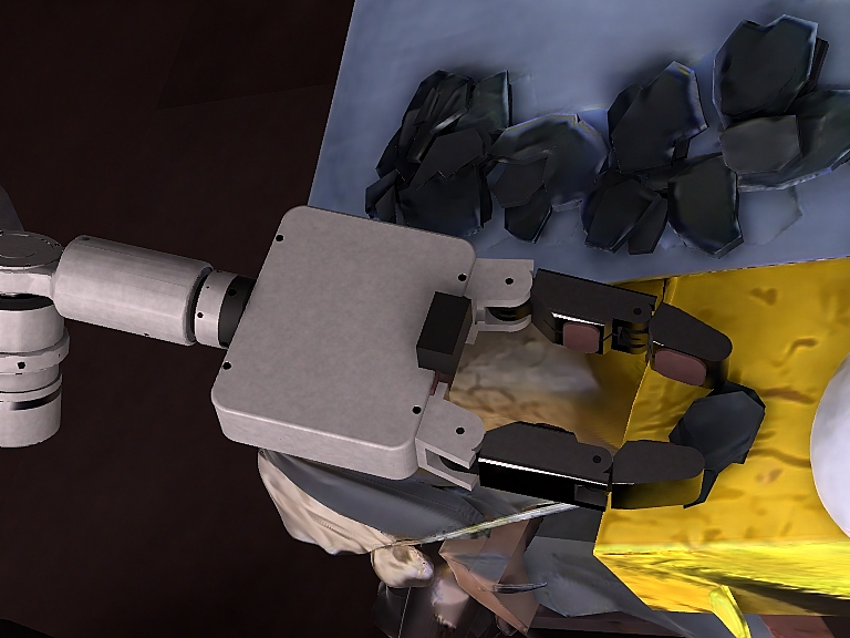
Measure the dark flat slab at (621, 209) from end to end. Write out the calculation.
True span ≈ 5.4 cm
Opposite edges: (594, 248), (641, 183)
Span in the image = sqrt((641 - 594)^2 + (248 - 183)^2) = 80 px
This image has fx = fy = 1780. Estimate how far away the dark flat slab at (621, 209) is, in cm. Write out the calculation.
Depth = focal length * true span / span in the image = 1780 * 5.4 / 80 = 120.2 cm
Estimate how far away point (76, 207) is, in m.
2.882
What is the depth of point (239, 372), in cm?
105.9
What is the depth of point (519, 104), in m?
1.285
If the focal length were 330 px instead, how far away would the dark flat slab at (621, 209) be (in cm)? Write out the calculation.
Depth = focal length * true span / span in the image = 330 * 5.4 / 80 = 22.3 cm
